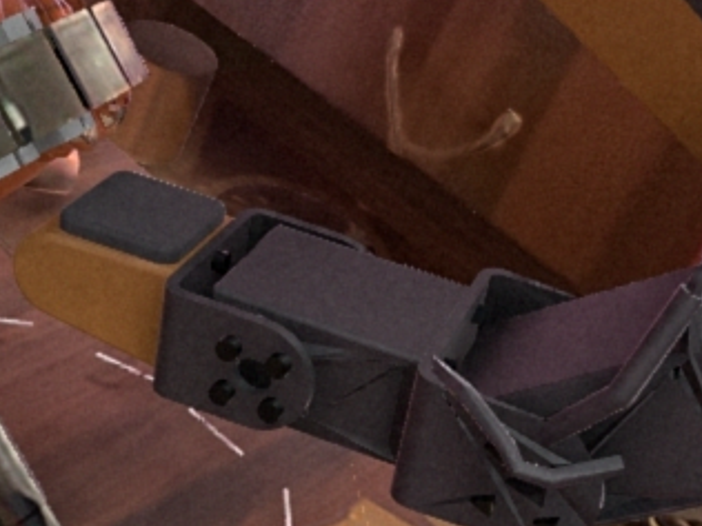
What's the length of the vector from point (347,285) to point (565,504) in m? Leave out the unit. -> 0.050
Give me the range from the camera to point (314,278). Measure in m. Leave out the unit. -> 0.235
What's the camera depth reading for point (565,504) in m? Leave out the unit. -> 0.213
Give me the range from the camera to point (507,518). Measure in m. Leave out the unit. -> 0.216
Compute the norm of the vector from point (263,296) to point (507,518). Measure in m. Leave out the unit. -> 0.051
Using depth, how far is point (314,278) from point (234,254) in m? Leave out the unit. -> 0.021
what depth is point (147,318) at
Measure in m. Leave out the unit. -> 0.235
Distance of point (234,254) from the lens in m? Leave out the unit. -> 0.250
